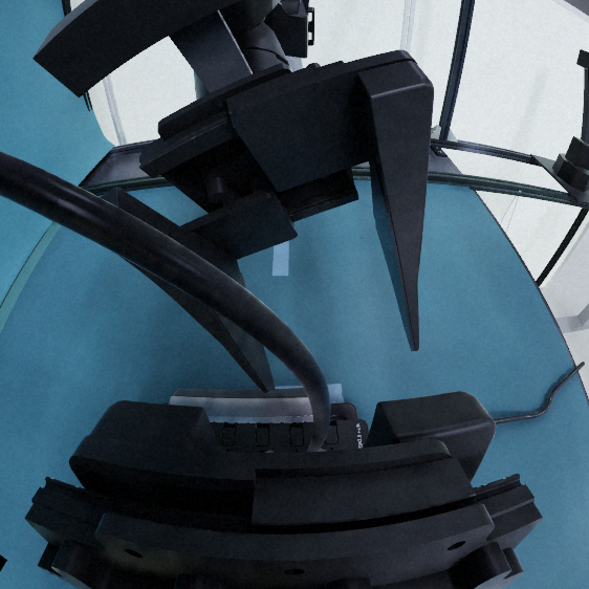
How far into the scene is the point at (x=301, y=24), counting from the camera? Use cm. Format: JSON

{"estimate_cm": 14.8}

Find the depth of the point at (x=270, y=63). Use cm. Format: JSON

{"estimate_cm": 11.9}

For the log: distance between the point at (x=114, y=509) and the black usb cable located at (x=57, y=203)? Use cm. Format: JSON

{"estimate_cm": 4.4}

